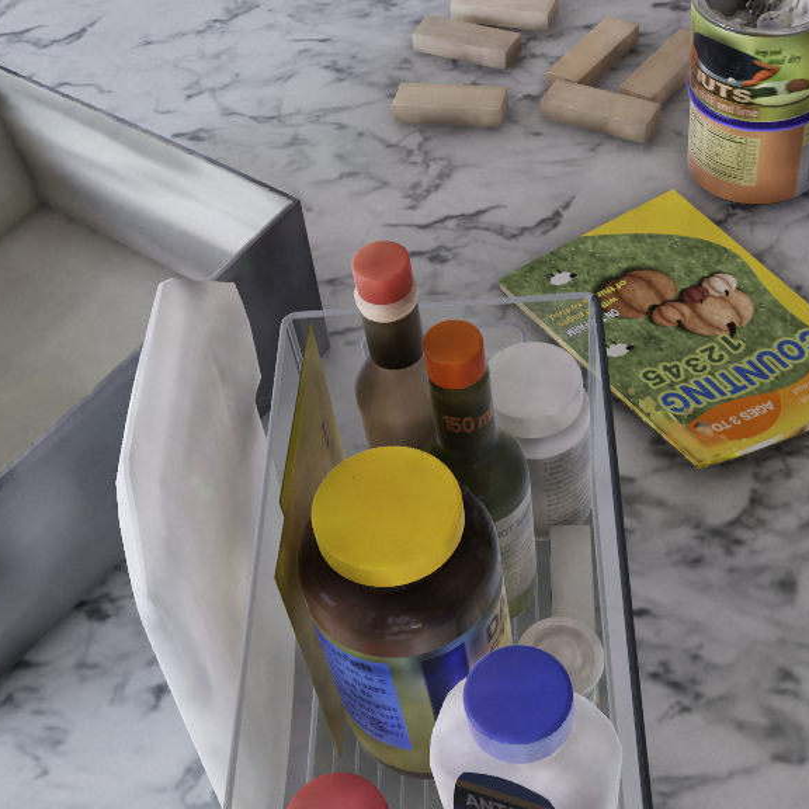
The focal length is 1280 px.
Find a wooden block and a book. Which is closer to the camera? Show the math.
Wooden block: pixel (638, 111), depth ≈ 83.4 cm
Book: pixel (739, 336), depth ≈ 70.6 cm
Depths: 70.6 < 83.4
Answer: book
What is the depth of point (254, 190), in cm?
67.9
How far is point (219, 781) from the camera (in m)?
0.49
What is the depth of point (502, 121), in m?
0.86
